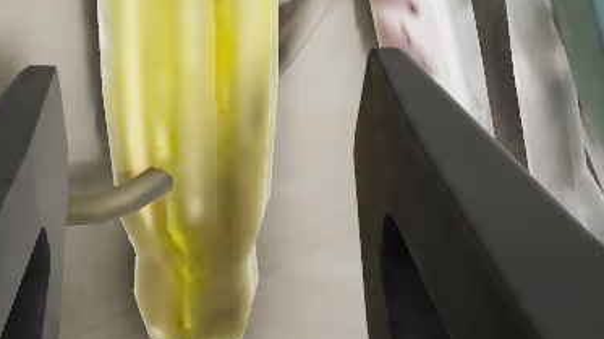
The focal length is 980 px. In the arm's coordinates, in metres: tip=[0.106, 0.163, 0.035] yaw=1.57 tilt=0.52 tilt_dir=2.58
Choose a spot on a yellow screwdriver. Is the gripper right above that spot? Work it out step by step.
Yellow screwdriver: at (164, 33)
Going straight down, the gripper lands at: (184, 78)
Error right in the image ≈ -0.002 m
Error up in the image ≈ 0.005 m
Image right, in the arm's axes = (cos(yaw), sin(yaw)) = (cos(1.57), sin(1.57)) = (0.001, 1.000)
Image up, in the arm's axes = (-sin(yaw), cos(yaw)) = (-1.000, 0.001)
Move = error right · image right + error up · image up = -0.002 · (0.001, 1.000) + 0.005 · (-1.000, 0.001) = (-0.005, -0.002) m
Goal = tip + move = (0.106, 0.163) + (-0.005, -0.002) = (0.101, 0.161) m
Length of the move = √((-0.005)² + (-0.002)²) = 0.005 m
Lined up (within 0.02 m)? 0.005 < 0.02, so yes
